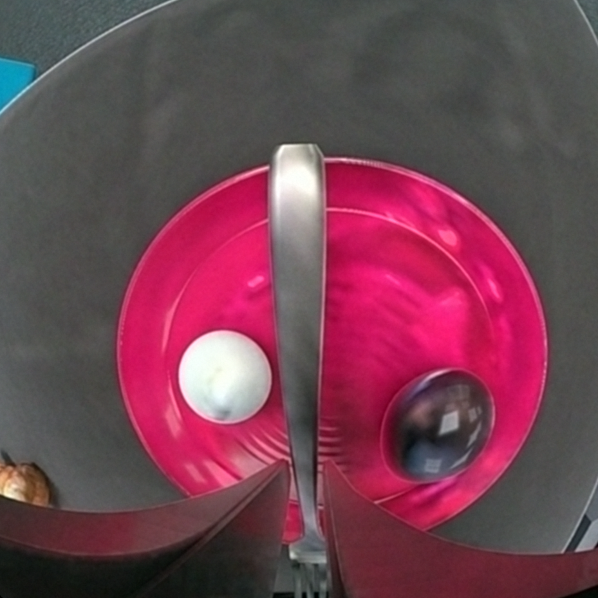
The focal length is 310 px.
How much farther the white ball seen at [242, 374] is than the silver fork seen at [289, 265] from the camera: 2.7 cm.
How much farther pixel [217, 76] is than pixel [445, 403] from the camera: 2.4 cm.
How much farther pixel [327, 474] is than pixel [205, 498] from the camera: 2.4 cm.
